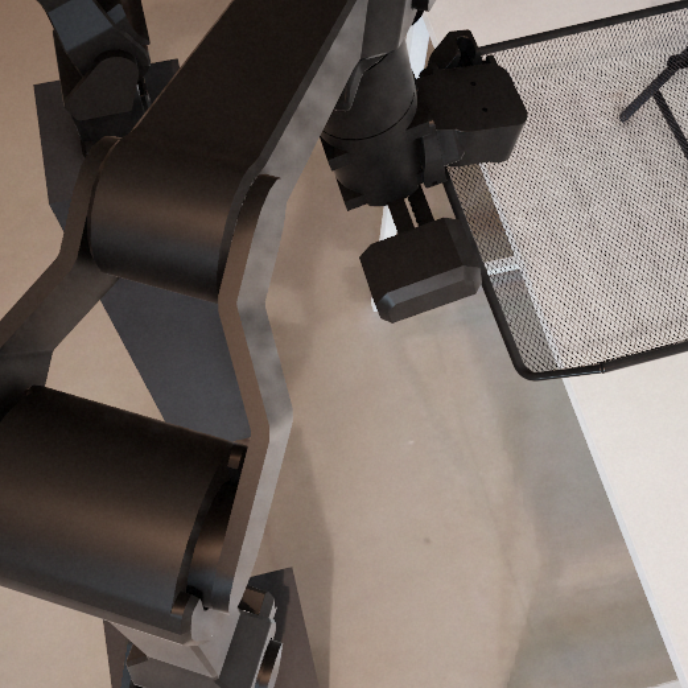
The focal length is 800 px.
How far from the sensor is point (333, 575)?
51.64 inches

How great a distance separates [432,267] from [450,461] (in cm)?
100.0

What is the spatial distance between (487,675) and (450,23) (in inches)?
37.93

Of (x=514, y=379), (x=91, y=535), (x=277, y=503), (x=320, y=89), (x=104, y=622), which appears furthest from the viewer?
(x=514, y=379)

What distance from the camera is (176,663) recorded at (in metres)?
0.379

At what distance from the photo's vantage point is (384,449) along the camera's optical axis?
4.612 feet

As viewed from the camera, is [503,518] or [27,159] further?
[27,159]

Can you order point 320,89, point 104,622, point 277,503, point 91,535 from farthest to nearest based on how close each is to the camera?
point 277,503, point 104,622, point 320,89, point 91,535

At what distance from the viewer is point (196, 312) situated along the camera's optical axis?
0.949 m

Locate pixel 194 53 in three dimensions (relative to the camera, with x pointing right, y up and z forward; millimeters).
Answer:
(-45, 88, 241)

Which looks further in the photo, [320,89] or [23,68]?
[23,68]

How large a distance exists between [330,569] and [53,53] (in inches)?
50.32

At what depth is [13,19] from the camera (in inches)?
71.08

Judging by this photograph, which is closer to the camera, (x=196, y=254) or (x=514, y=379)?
(x=196, y=254)

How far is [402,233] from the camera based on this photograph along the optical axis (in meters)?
0.455

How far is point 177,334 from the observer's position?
3.242 ft

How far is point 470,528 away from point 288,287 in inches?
22.18

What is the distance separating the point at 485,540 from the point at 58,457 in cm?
122.2

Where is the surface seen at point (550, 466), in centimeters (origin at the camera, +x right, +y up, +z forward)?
(36.1, -21.5, 140.2)

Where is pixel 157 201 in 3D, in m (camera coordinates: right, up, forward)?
(-0.047, 0.036, 0.199)

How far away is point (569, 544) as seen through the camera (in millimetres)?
1346

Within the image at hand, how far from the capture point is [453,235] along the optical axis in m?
0.449

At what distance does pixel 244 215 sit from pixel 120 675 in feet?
1.483
